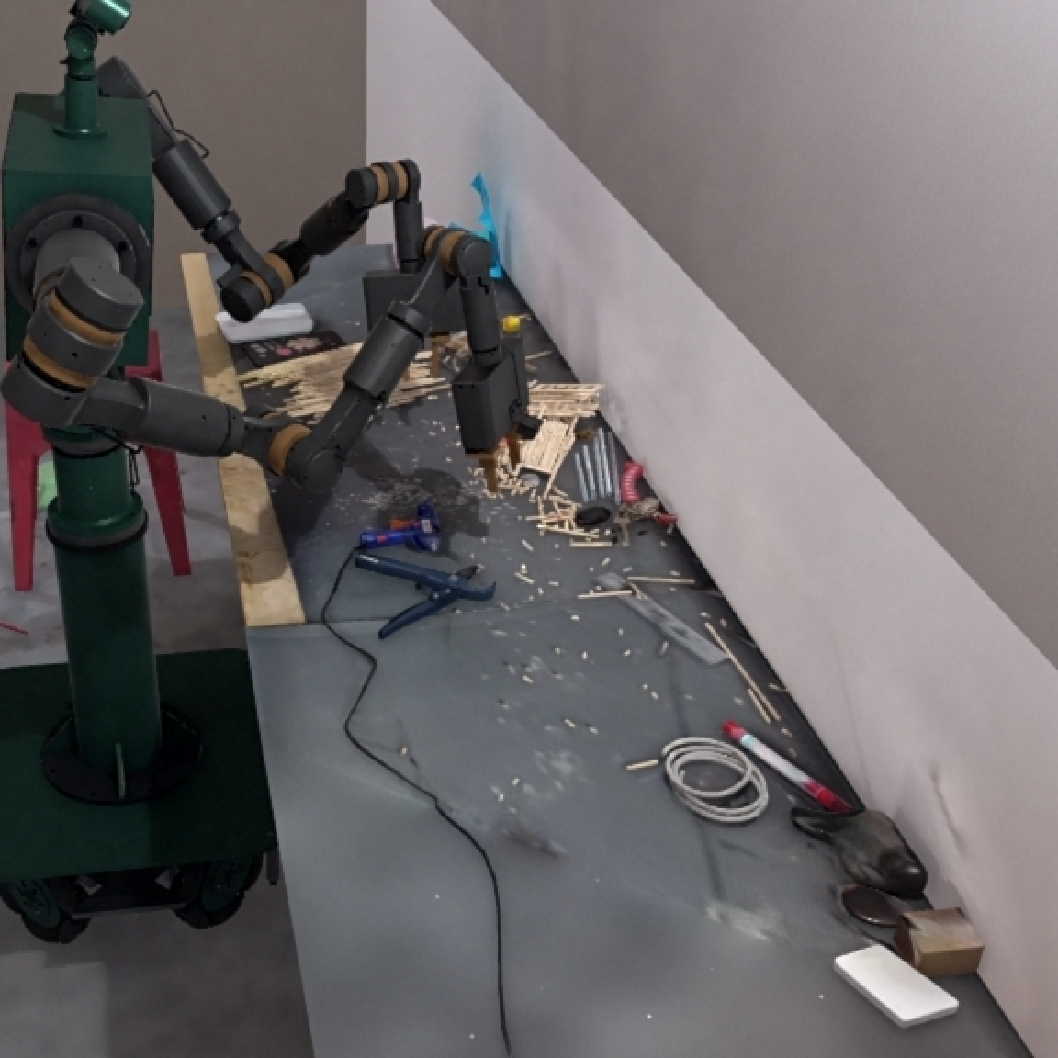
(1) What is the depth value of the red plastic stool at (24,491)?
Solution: 3.1 m
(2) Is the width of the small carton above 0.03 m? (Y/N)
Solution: Y
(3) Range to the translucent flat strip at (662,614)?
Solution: 1.9 m
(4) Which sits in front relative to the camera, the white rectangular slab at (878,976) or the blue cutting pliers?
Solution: the white rectangular slab
